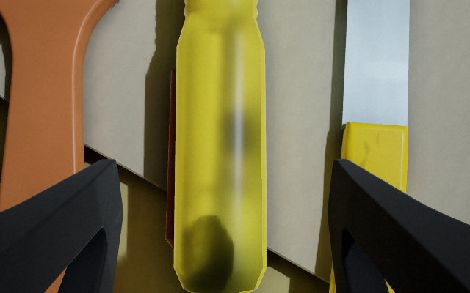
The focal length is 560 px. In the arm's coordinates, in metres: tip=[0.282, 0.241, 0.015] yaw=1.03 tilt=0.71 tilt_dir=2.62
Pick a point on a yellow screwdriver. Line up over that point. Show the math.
Yellow screwdriver: pixel (205, 193)
Where the gripper would land: (229, 196)
Gap right in the picture ≈ -0.007 m
Gap up in the picture ≈ 0.002 m
Picture right, in the arm's axes = (cos(yaw), sin(yaw)) = (cos(1.03), sin(1.03)) = (0.515, 0.857)
Picture up, in the arm's axes = (-sin(yaw), cos(yaw)) = (-0.857, 0.515)
Move = gap right * picture right + gap up * picture up = -0.007 * (0.515, 0.857) + 0.002 * (-0.857, 0.515) = (-0.005, -0.005) m
Target = tip + move = (0.282, 0.241) + (-0.005, -0.005) = (0.277, 0.236) m
Distance to move = sqrt((-0.005)^2 + (-0.005)^2) = 0.007 m
Already lined up (within 0.02 m)? 0.007 < 0.02, so yes
